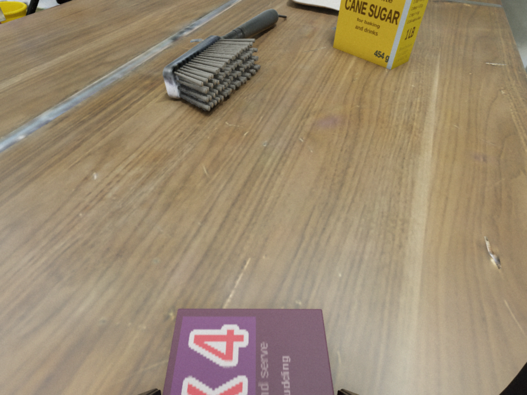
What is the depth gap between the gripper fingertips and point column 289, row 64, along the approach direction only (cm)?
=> about 36.6 cm
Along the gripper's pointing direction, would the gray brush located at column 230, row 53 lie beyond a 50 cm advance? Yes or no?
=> no
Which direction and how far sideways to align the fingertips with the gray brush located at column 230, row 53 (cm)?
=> left by 2.4 cm
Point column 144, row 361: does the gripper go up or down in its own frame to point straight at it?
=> down
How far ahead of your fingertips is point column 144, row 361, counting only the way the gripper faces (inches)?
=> about 1.2 in
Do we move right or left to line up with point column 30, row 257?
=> left
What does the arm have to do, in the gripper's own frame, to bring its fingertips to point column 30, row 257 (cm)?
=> left by 14.2 cm, up by 1.8 cm, forward by 8.9 cm
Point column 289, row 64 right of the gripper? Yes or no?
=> yes
